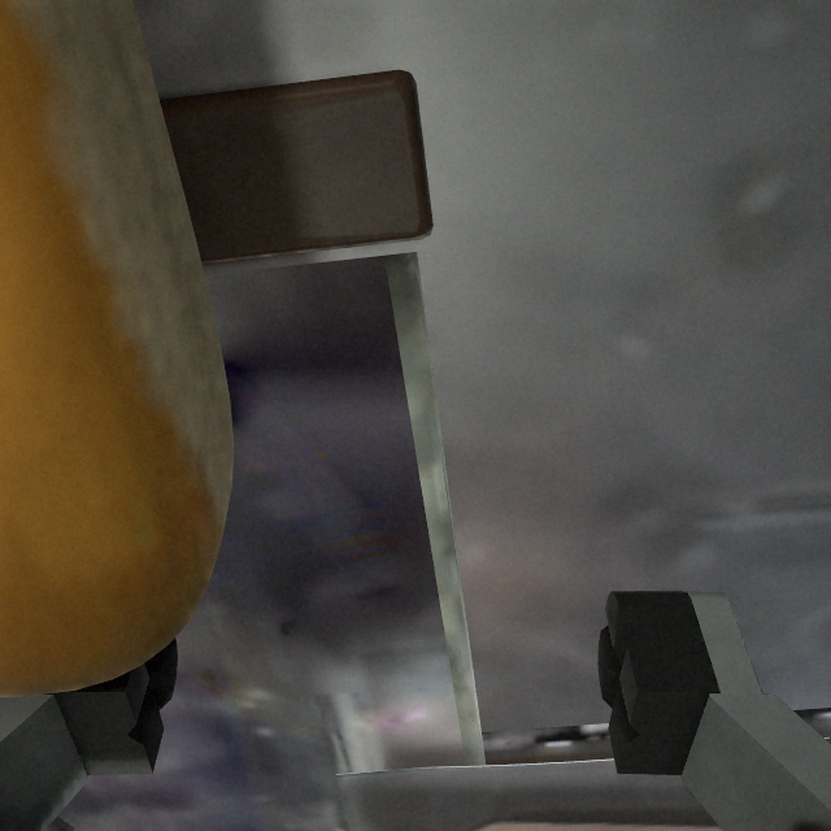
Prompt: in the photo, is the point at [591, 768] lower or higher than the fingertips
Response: Lower

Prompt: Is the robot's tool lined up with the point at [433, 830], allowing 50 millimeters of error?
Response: No

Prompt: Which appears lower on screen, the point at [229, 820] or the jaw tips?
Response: The point at [229, 820]

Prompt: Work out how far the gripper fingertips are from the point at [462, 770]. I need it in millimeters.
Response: Approximately 60 millimeters

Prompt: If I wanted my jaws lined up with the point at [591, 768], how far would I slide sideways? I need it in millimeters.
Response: 36 millimeters right

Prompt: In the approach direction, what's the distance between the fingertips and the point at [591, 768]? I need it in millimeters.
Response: Approximately 9 millimeters

